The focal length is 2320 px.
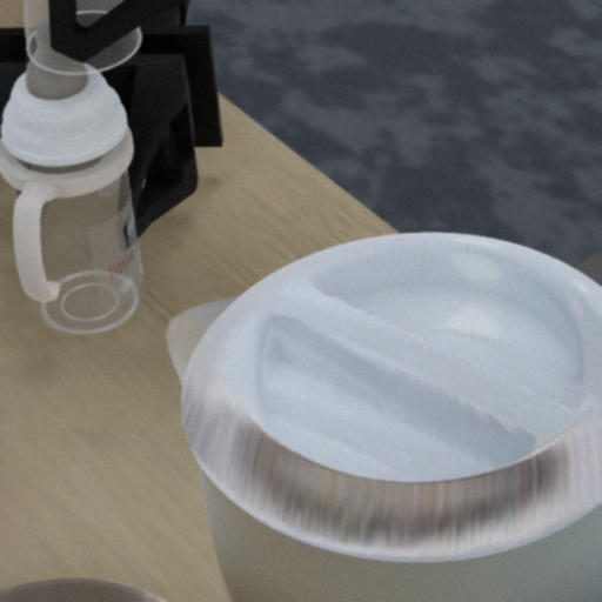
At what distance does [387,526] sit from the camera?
592 mm

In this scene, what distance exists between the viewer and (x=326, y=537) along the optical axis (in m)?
0.595

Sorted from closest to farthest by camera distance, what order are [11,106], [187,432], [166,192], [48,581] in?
[187,432] < [48,581] < [11,106] < [166,192]

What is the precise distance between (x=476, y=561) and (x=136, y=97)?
0.439m

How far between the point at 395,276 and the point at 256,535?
0.104 meters

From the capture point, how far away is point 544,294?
2.176 feet

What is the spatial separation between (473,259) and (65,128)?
29.4cm

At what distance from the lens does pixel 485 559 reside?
596mm

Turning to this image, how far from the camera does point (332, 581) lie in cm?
60.8

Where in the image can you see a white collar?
[58, 121]

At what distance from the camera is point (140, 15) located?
34.63 inches

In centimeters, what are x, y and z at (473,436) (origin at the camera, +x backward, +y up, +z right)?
(-62.2, -3.6, 4.6)

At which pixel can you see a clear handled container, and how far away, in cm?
(57, 215), 94.7 cm

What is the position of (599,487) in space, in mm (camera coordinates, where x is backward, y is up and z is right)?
(-604, -49, 78)

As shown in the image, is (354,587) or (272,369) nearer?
(354,587)

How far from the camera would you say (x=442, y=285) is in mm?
682

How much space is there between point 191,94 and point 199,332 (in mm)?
361

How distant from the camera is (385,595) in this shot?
605 mm

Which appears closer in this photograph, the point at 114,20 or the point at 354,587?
the point at 354,587
